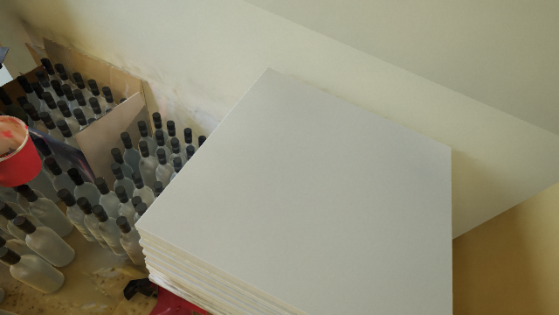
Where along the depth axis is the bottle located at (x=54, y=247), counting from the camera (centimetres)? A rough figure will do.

96 centimetres

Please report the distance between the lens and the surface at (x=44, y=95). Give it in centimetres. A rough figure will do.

110 centimetres

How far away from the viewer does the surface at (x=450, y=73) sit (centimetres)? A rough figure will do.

70 centimetres

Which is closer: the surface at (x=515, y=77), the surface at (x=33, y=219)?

The surface at (x=515, y=77)

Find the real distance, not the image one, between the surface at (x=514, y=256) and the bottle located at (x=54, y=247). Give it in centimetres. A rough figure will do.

148 centimetres

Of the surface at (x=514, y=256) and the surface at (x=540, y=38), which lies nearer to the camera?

The surface at (x=540, y=38)

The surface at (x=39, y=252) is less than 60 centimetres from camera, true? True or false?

False

